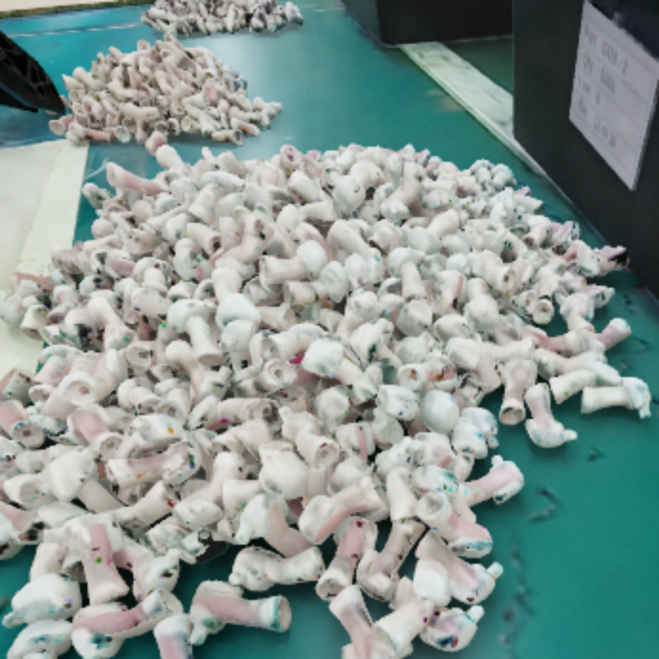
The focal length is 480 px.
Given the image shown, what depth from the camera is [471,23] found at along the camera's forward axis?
21.81 inches

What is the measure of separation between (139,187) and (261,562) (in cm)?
18.5

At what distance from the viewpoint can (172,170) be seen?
252mm

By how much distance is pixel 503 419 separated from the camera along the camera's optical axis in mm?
151

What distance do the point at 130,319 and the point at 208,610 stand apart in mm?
118

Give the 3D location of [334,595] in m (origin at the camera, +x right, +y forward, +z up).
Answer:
(0.001, 0.111, -0.068)

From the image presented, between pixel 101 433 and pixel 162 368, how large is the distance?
0.094 feet

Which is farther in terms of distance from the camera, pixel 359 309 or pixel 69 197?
pixel 69 197

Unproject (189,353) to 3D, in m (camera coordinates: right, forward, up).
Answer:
(-0.040, 0.173, -0.013)

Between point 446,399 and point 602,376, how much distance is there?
5.7 centimetres

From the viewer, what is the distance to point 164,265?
20.8 cm

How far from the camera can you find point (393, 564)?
4.35 inches

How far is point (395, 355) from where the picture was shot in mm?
165

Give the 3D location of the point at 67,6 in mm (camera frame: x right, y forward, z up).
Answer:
(-267, 794, 323)

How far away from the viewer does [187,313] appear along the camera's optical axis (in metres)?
0.17

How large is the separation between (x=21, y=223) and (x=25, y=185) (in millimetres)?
51

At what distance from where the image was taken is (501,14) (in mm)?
551

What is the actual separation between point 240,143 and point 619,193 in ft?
0.83

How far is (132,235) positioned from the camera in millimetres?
223
